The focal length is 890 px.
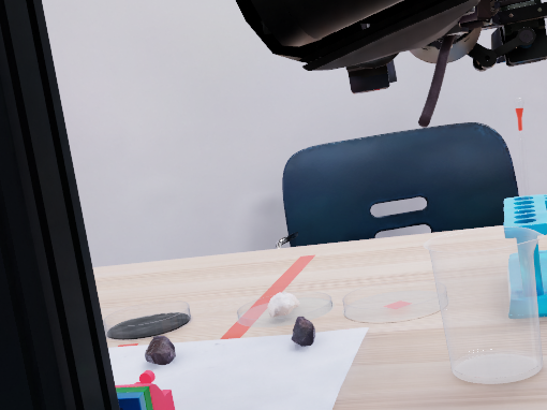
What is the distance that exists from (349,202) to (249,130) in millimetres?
268

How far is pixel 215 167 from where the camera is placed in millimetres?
1833

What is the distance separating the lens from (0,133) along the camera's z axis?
45.2 cm

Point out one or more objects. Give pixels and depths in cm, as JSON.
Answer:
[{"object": "empty clear petri dish", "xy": [379, 310], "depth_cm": 77.7}, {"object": "clear beaker", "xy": [488, 310], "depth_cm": 59.1}]

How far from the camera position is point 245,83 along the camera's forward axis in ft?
6.068

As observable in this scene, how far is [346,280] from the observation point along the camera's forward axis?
95.1cm

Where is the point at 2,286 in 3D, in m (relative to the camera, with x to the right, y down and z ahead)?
(-0.143, 0.043, 0.467)

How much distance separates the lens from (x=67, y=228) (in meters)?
0.494

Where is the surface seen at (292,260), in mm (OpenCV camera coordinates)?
(23, 68, 1098)

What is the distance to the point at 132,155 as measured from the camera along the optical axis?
1.758 metres

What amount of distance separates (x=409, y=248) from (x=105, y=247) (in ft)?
2.767

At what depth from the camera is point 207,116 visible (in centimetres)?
181.9

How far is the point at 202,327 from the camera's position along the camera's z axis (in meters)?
0.853

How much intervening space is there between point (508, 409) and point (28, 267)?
30.5 centimetres

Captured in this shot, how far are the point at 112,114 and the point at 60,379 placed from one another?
131.1cm
